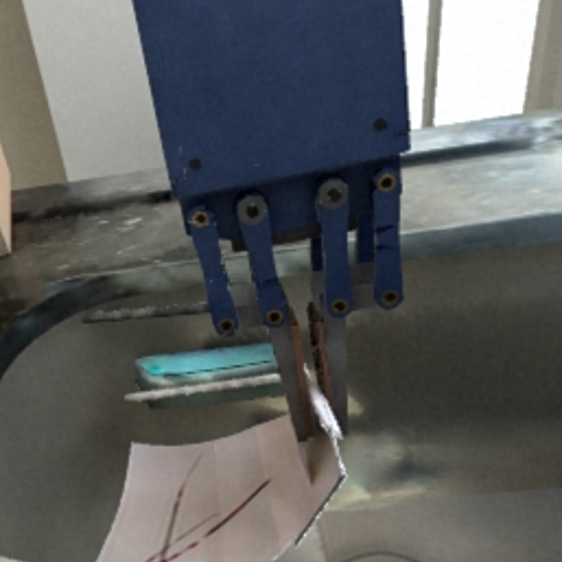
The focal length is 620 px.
what is the distance from camera to the turquoise sponge located at (265, 366) minus the distance to the curled paper located at (202, 523)
Round it. Answer: Roughly 13cm
what is the distance from camera to the surface at (66, 558) minus the distance to the surface at (248, 473)
Round it. Answer: Roughly 9cm
what is the distance from camera to the surface at (169, 414) minus the distance to the surface at (195, 519)
Round it. Answer: Roughly 18cm
what is the distance from camera to the surface at (75, 25) minus the distance to the surface at (169, 20)
Round it. Answer: Roughly 155cm
i need the depth for the surface at (265, 178)
Round it. Answer: Roughly 22cm
